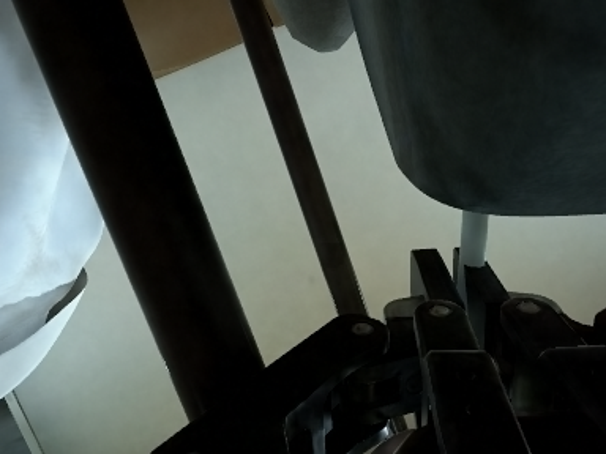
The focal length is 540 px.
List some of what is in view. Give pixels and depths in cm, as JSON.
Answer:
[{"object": "clothes rack", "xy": [212, 334], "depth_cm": 10.7}]

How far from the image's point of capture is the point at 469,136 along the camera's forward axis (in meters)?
0.087

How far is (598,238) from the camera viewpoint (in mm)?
1885

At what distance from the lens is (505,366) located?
12.5 centimetres

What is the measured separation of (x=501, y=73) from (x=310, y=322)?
209.3 centimetres

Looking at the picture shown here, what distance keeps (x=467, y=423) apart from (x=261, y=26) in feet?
0.924

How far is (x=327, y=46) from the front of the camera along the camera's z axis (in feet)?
1.131

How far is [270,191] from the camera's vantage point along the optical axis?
203.9cm

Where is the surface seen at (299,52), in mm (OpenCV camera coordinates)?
(-13, -618, 1919)

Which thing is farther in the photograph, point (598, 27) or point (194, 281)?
point (194, 281)

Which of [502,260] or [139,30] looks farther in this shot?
[502,260]

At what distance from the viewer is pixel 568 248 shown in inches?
75.11

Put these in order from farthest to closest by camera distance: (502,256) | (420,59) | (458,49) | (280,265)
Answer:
(280,265)
(502,256)
(420,59)
(458,49)

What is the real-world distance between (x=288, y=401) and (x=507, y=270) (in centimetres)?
201.3

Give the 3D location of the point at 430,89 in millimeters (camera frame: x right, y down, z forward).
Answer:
(23, -25, 95)

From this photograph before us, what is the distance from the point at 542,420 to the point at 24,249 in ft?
0.997

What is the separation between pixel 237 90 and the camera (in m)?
1.981

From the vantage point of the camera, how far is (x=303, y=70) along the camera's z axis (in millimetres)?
1928
